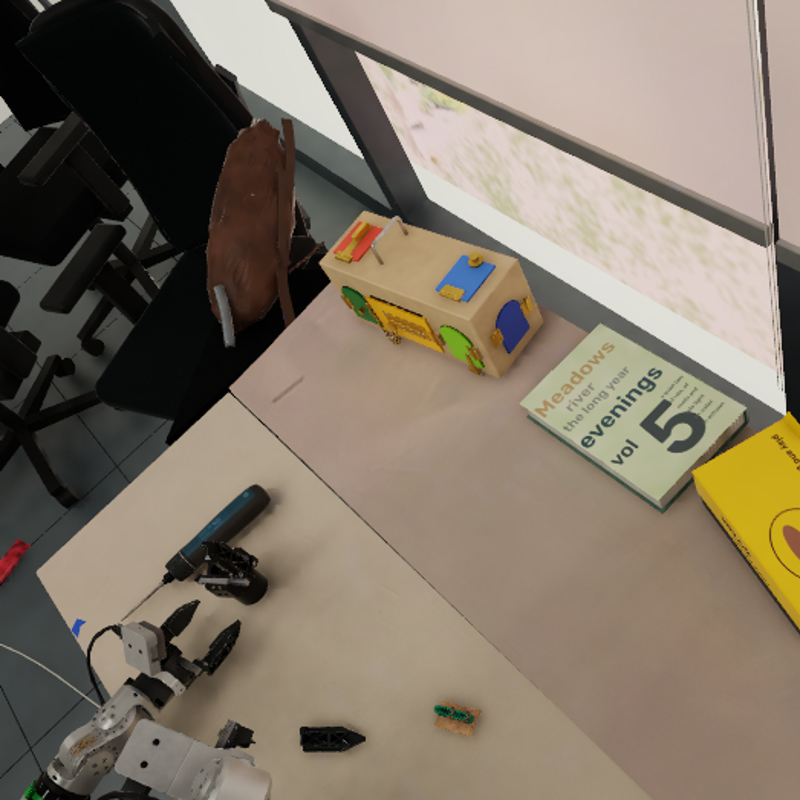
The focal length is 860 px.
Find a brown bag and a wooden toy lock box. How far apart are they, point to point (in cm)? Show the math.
Brown bag: pixel (289, 144), depth ≈ 158.9 cm
Wooden toy lock box: pixel (485, 302), depth ≈ 113.0 cm
Gap across the image ≈ 53.7 cm
Depth gap = 158.9 - 113.0 = 45.9 cm
Straight-line distance = √(gap across the image² + depth gap²) = √(53.7² + 45.9²) = 70.6 cm
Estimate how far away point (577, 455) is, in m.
1.120
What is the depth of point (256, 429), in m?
1.341
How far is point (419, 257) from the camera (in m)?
1.211
